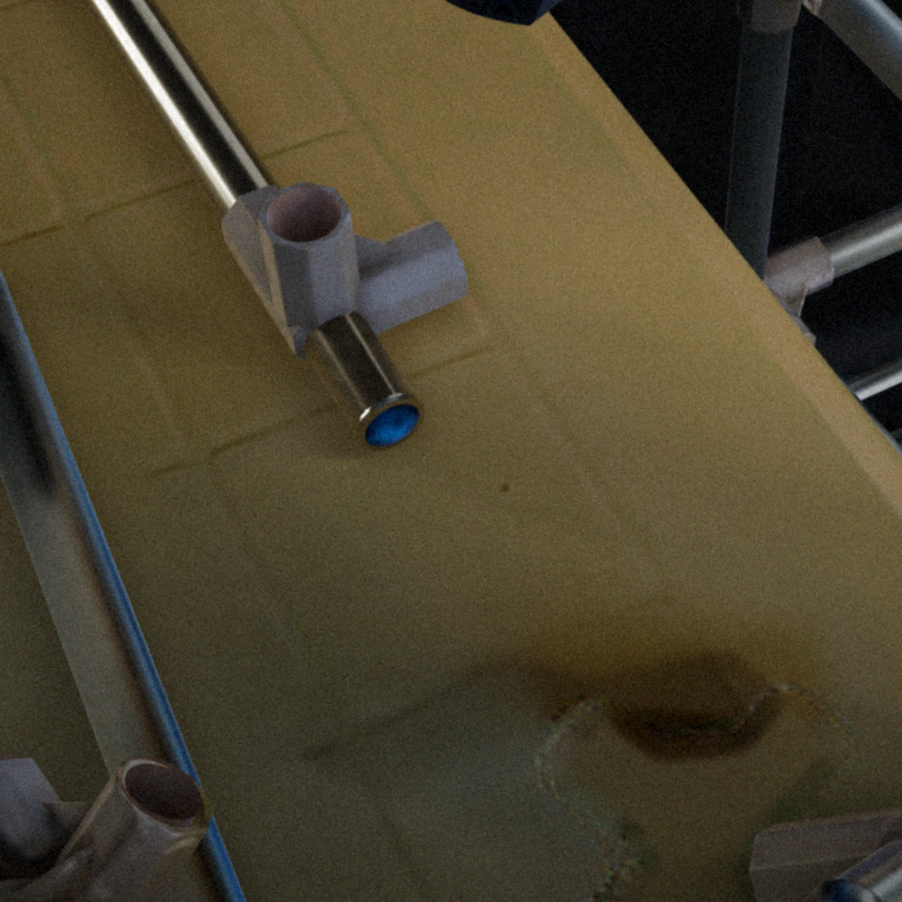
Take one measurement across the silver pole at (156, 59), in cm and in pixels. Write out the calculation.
Real span ≈ 2.1 cm
Endpoints: (130, 77), (182, 43)
Span in pixels = sqrt((182 - 130)^2 + (77 - 43)^2) = 62 px
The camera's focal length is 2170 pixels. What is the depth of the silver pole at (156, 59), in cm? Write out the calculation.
Distance from the camera = focal length * real span / span in pixels = 2170 * 2.1 / 62 = 73.5 cm
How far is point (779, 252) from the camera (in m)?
1.045
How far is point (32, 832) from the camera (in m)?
0.543
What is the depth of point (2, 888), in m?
0.518
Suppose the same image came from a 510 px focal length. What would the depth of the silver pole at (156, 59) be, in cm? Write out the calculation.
Distance from the camera = focal length * real span / span in pixels = 510 * 2.1 / 62 = 17.3 cm
